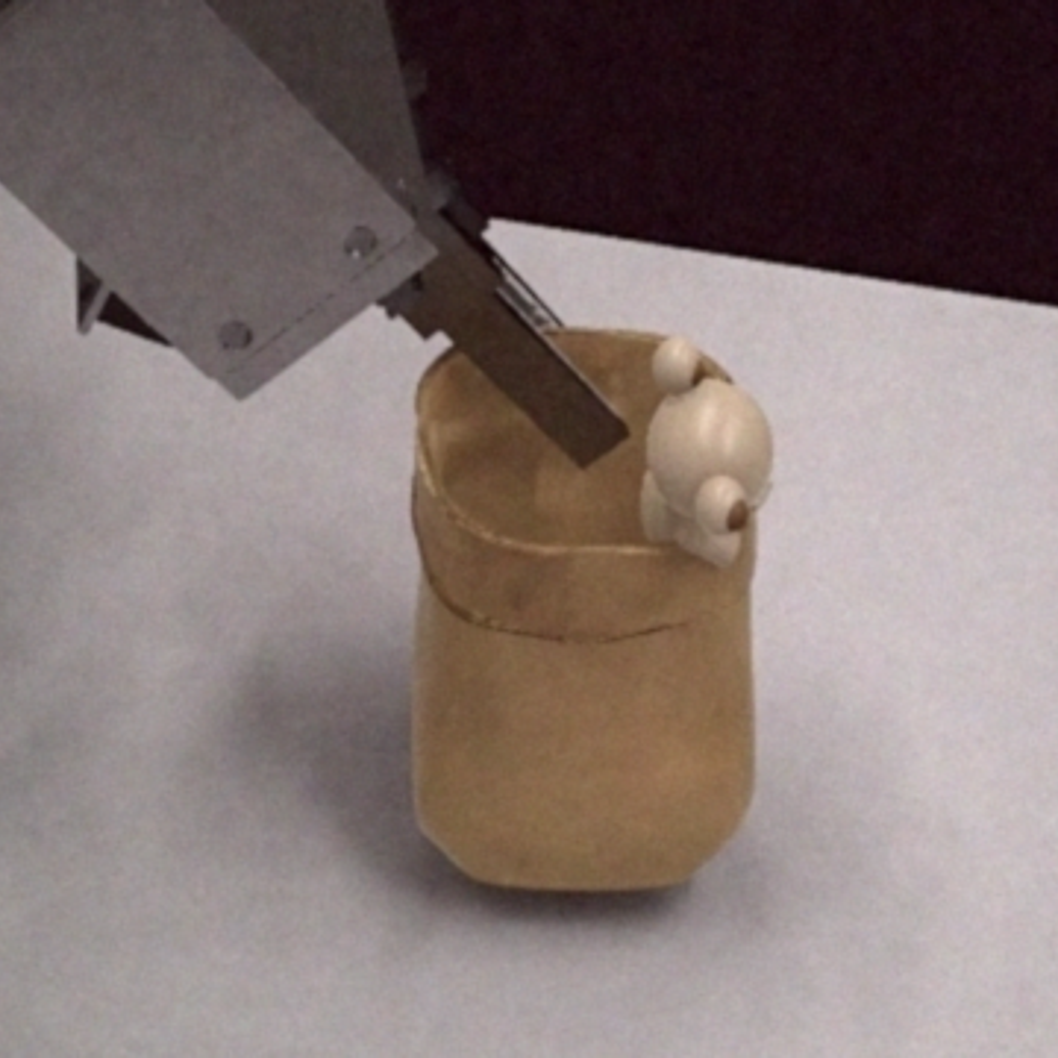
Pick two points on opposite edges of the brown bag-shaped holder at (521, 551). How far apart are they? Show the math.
Physical span ~ 10.7 cm
Edges: (592, 329), (592, 890)
Span in pixels = 890 - 329 = 561 px
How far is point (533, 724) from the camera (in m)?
0.508
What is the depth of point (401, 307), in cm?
45.3
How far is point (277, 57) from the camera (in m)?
0.433
